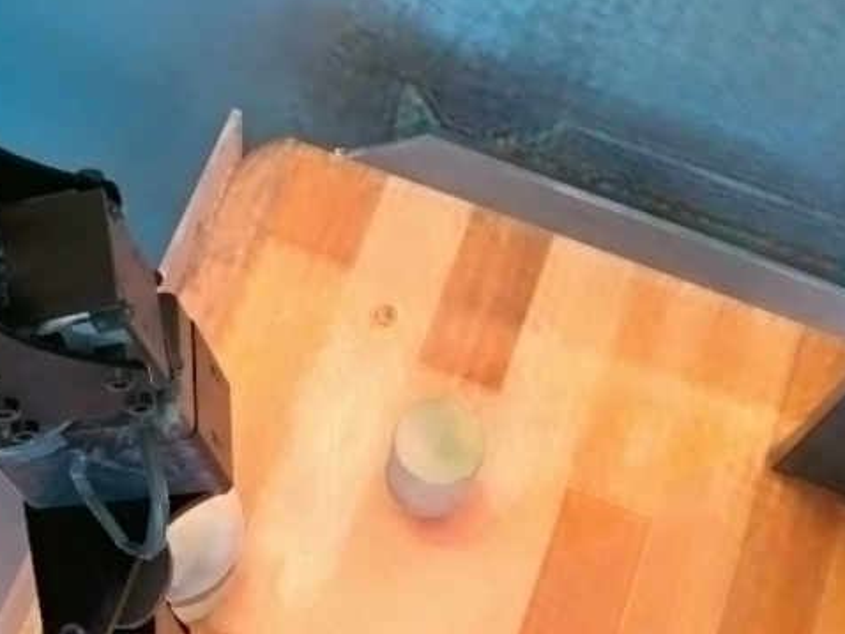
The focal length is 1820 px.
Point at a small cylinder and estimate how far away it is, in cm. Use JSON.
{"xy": [425, 451], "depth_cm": 55.1}
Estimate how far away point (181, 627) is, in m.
0.450
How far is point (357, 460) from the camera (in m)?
0.578
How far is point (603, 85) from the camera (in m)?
0.652
